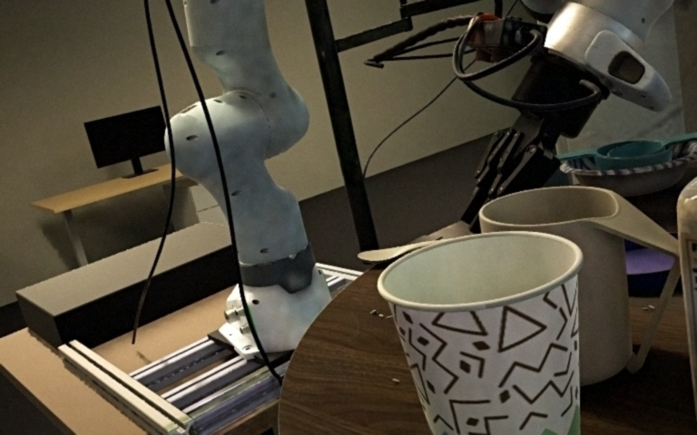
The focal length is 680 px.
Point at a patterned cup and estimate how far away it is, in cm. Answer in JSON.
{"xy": [464, 322], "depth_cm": 25.9}
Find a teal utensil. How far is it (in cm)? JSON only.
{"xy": [652, 146], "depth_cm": 77.1}
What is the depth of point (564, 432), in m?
0.284
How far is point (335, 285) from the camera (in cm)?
128.0
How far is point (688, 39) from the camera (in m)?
1.994
